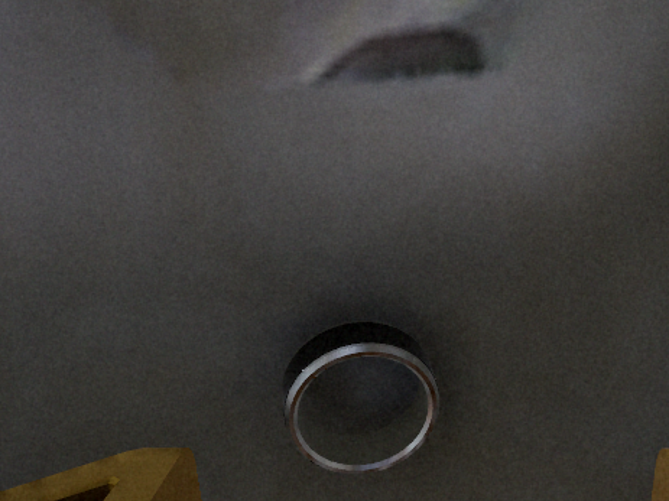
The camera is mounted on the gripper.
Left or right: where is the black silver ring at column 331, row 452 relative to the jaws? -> The black silver ring at column 331, row 452 lies to the gripper's left.
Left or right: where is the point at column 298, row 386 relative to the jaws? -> The point at column 298, row 386 lies to the gripper's left.
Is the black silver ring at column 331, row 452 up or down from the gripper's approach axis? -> In the gripper frame, pointing straight at the black silver ring at column 331, row 452 requires the gripper to move down.
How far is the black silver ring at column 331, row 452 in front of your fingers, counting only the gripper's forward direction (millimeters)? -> The forward distance from the fingertips along the tool axis to the black silver ring at column 331, row 452 is 37 millimeters.
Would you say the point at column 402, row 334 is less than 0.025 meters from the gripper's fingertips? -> No.
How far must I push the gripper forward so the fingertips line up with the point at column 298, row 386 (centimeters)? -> Counting only the direction the gripper points, the point at column 298, row 386 is ahead of the jaw tips by 4 centimeters.
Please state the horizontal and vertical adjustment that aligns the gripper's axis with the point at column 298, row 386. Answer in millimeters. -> To center the point at column 298, row 386 on the tool axis, the gripper moves 17 millimeters left and 18 millimeters down.
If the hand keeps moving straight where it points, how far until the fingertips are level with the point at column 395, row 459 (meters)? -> Along where the gripper points, the separation between its tips and the point at column 395, row 459 is 0.04 meters.
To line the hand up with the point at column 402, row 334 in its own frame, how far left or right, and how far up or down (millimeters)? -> Aligning the claw with the point at column 402, row 334 in the tool frame takes 4 millimeters left and 16 millimeters down.
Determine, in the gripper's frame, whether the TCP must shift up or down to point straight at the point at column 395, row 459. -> In the gripper frame, the vertical direction toward the point at column 395, row 459 is down.
